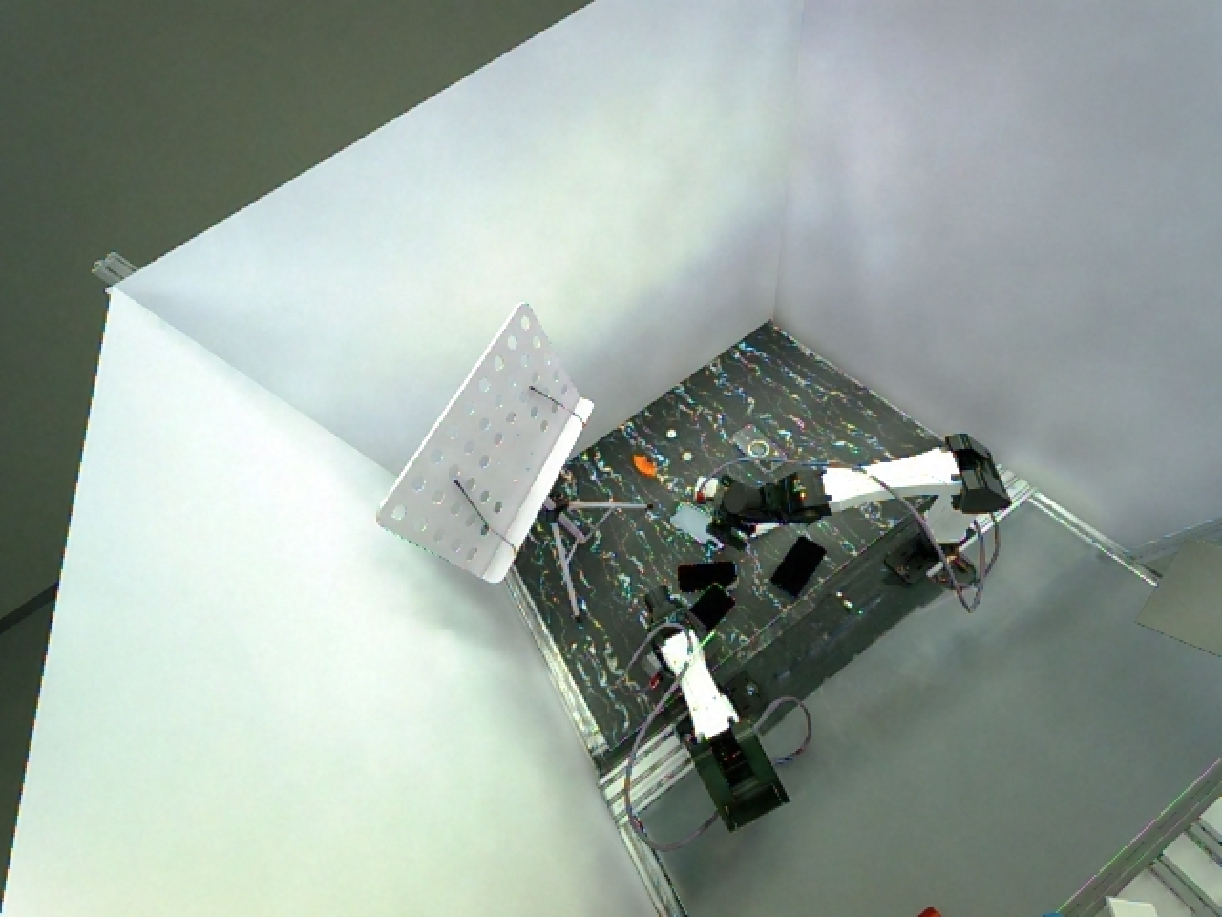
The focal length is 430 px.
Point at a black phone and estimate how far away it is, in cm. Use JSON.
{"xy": [697, 581], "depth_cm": 106.7}
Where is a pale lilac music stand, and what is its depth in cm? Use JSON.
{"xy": [526, 447], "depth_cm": 76.5}
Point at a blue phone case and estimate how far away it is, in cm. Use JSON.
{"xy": [695, 530], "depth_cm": 113.6}
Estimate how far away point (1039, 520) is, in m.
0.960
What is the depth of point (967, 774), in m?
0.795
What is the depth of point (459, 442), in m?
0.624
